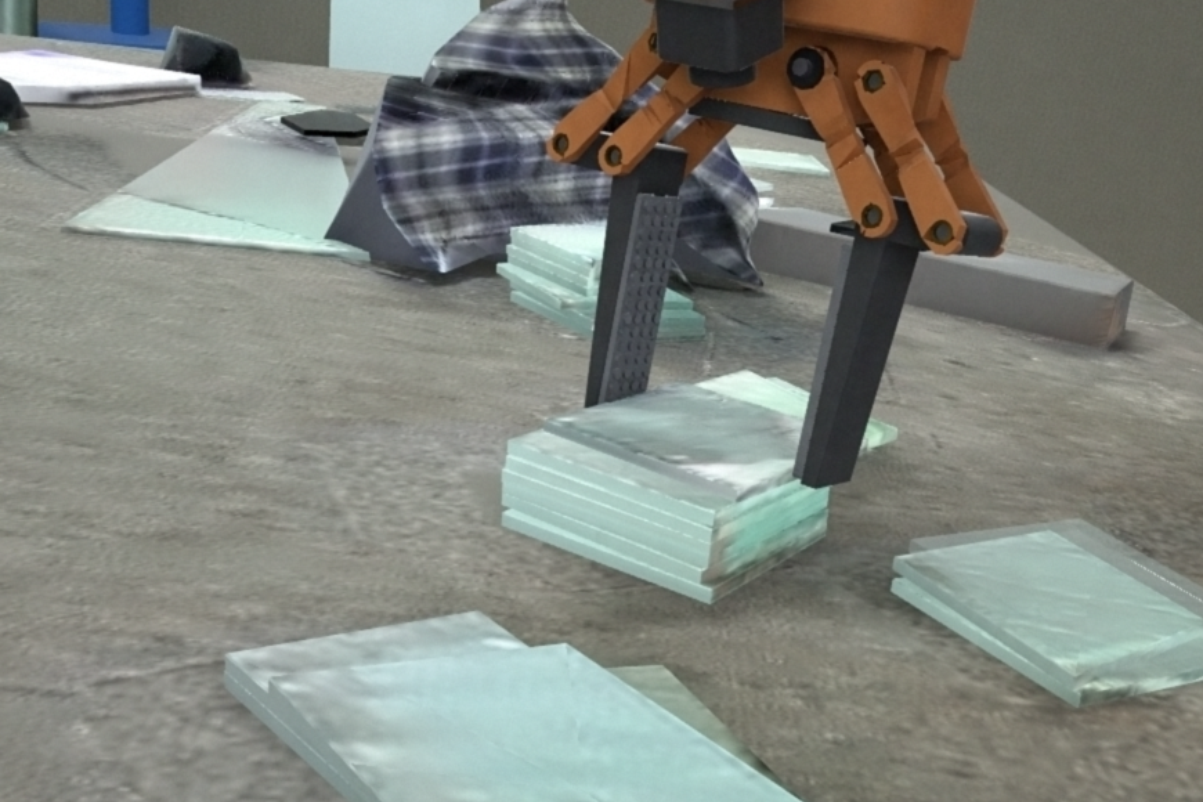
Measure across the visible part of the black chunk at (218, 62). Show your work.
Actual span: about 7.0 cm
Edge pixels: (167, 46), (250, 73)
Apparent span = sqrt((250 - 167)^2 + (73 - 46)^2) = 87 px
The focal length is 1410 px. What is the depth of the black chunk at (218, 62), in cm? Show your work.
Distance = focal length * actual span / apparent span = 1410 * 7.0 / 87 = 113.4 cm
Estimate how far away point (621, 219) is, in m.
0.40
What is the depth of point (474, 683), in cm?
28.0
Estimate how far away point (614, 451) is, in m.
0.37
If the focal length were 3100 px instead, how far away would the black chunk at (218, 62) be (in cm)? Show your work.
Distance = focal length * actual span / apparent span = 3100 * 7.0 / 87 = 249.4 cm
